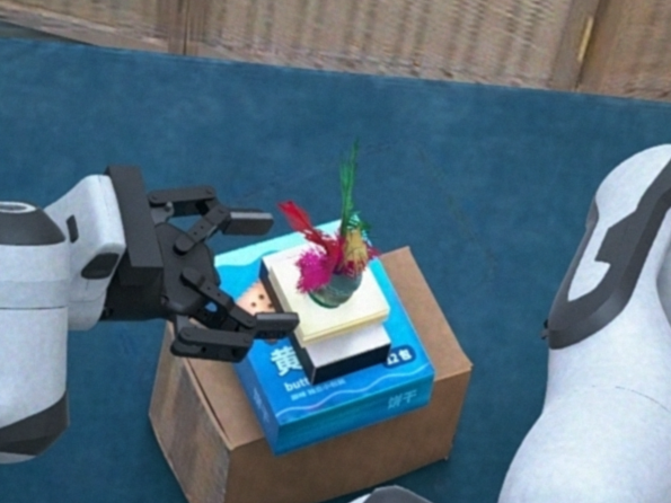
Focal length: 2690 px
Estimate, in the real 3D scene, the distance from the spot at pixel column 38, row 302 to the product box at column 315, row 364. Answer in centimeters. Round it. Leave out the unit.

32

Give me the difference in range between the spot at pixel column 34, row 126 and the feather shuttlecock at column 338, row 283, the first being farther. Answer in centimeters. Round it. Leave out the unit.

39

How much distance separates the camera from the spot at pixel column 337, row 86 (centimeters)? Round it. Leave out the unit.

256

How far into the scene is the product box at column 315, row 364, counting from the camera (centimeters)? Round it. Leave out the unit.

212

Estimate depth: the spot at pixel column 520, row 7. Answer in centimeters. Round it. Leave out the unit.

306

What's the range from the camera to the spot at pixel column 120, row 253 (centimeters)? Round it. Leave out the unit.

196

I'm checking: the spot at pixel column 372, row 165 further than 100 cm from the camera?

Yes

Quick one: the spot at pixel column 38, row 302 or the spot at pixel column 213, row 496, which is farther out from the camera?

spot at pixel column 213, row 496

